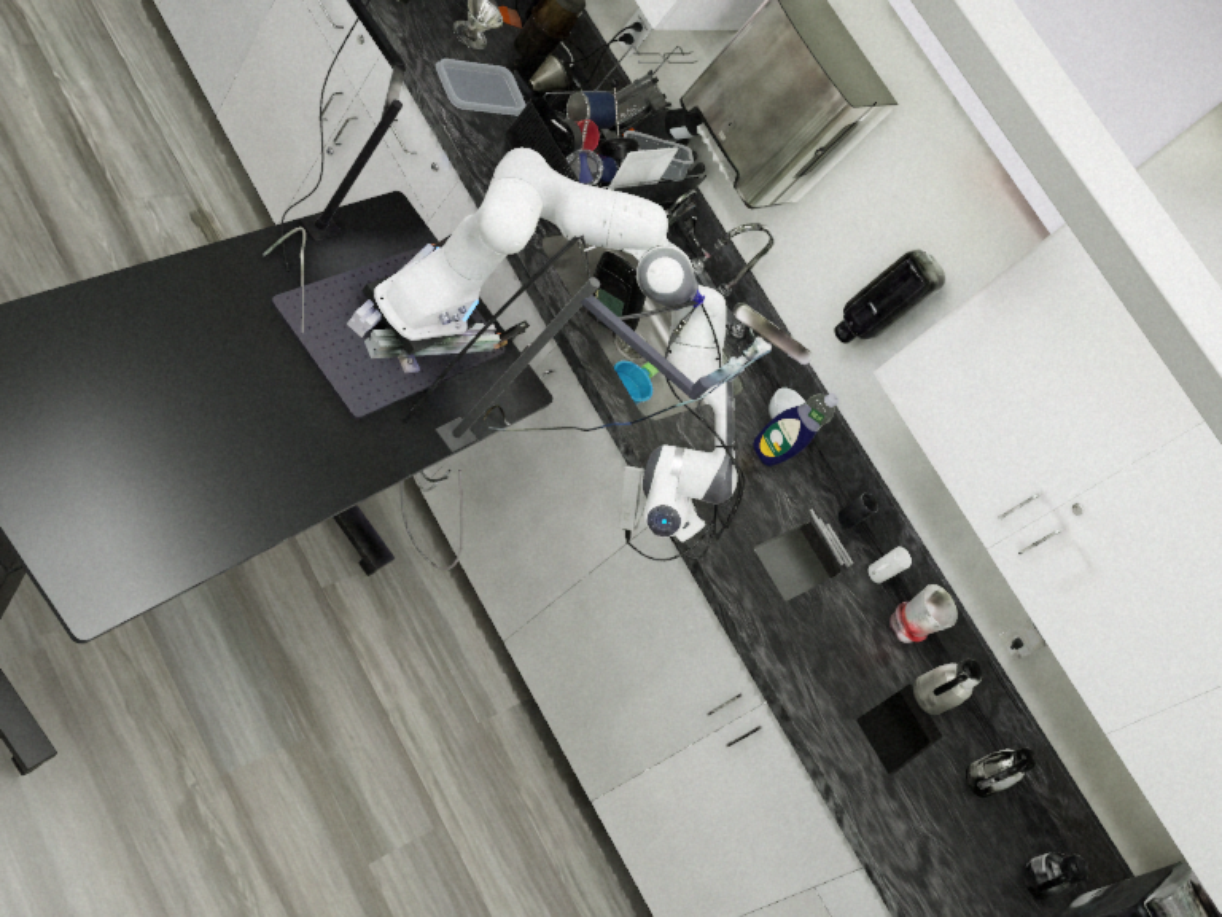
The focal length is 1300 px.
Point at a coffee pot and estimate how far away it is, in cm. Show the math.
Location: (941, 683)
Edge pixels: (916, 701), (981, 669)
Apparent size = sqrt((981 - 916)**2 + (701 - 669)**2) = 72 px
Actual size ~ 17.1 cm
Distance from the camera = focal length * actual size / apparent size = 1300 * 17.1 / 72 = 308.8 cm
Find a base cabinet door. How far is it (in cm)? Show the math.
Location: (630, 710)
Edge pixels: (580, 580), (678, 751)
Apparent size = sqrt((678 - 580)**2 + (751 - 580)**2) = 197 px
Actual size ~ 46.5 cm
Distance from the camera = focal length * actual size / apparent size = 1300 * 46.5 / 197 = 306.9 cm
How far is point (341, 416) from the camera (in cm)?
256.9
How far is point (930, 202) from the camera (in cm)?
296.7
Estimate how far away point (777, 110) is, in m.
2.944
